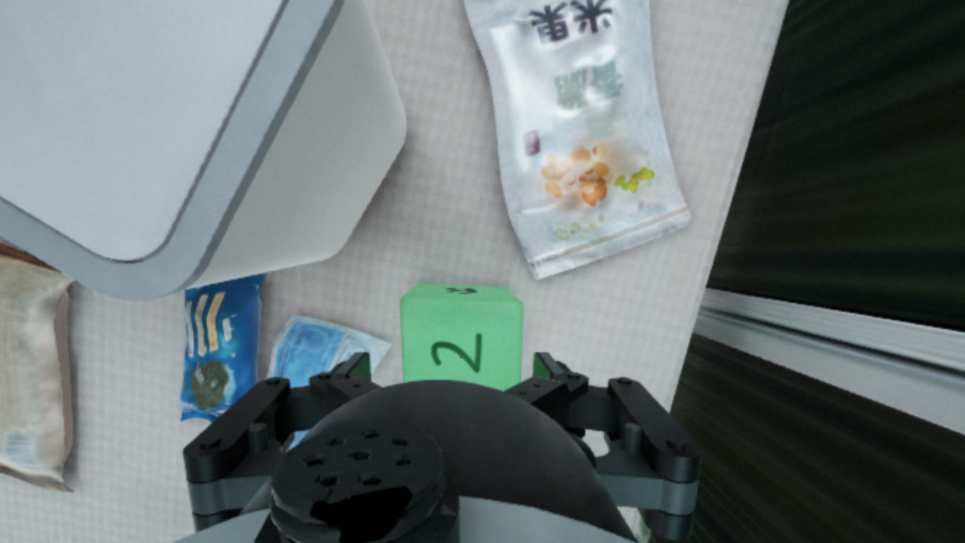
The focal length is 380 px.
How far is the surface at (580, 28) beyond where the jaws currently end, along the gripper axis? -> 65 mm along the approach axis.
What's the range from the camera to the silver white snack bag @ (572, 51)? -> Depth: 235 mm.
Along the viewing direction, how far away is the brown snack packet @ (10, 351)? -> 271 mm from the camera.
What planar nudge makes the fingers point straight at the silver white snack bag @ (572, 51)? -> 74 mm right and 182 mm up, then it's aligned.
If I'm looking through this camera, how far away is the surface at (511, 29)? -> Around 233 mm.
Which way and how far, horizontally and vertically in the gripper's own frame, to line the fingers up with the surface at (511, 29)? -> The alignment correction needed for the surface at (511, 29) in the tool frame is 36 mm right and 194 mm up.
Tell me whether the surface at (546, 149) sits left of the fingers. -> no
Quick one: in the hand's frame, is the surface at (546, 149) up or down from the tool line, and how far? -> The TCP, moving up or down in the tool frame to center on the surface at (546, 149), needs to go 125 mm up.
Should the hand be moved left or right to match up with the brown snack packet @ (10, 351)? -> Hmm, left.
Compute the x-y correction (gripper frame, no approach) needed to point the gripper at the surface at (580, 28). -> To center the surface at (580, 28) on the tool axis, the gripper moves 77 mm right and 194 mm up.
